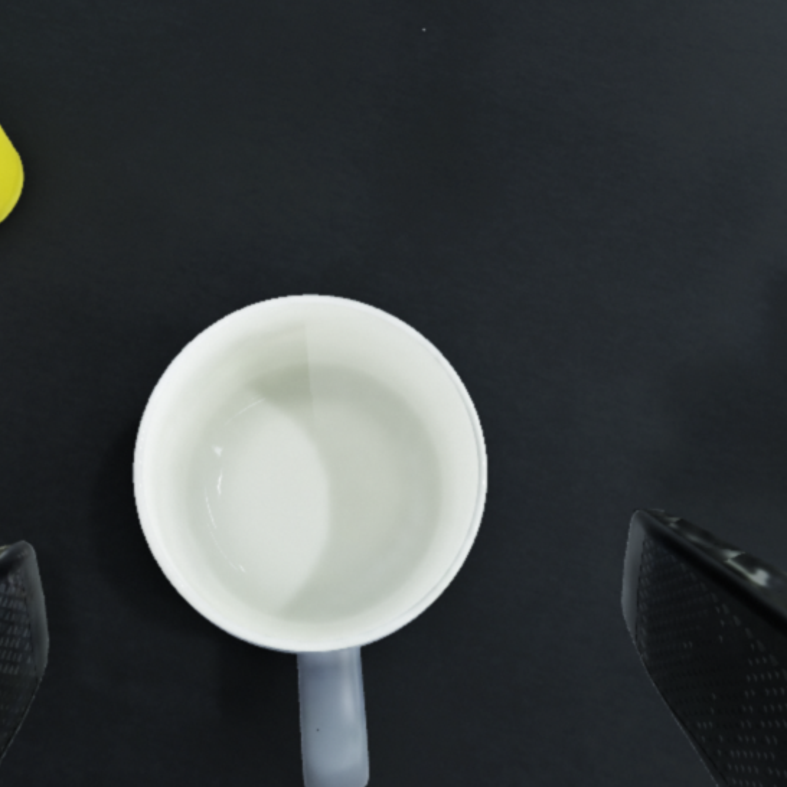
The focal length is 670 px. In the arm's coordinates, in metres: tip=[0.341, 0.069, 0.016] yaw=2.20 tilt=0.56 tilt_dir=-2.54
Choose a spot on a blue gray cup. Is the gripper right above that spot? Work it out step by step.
Blue gray cup: pixel (304, 433)
Spot straight below the gripper: (336, 557)
Gap right in the picture ≈ -0.009 m
Gap up in the picture ≈ 0.041 m
Picture right, in the arm's axes = (cos(yaw), sin(yaw)) = (cos(2.20), sin(2.20)) = (-0.589, 0.808)
Picture up, in the arm's axes = (-sin(yaw), cos(yaw)) = (-0.808, -0.589)
Move = gap right × picture right + gap up × picture up = -0.009 × (-0.589, 0.808) + 0.041 × (-0.808, -0.589) = (-0.028, -0.031) m
Goal = tip + move = (0.341, 0.069) + (-0.028, -0.031) = (0.313, 0.038) m
Length of the move = √((-0.028)² + (-0.031)²) = 0.042 m
Lined up (within 0.02 m)? 0.042 ≥ 0.02, so no
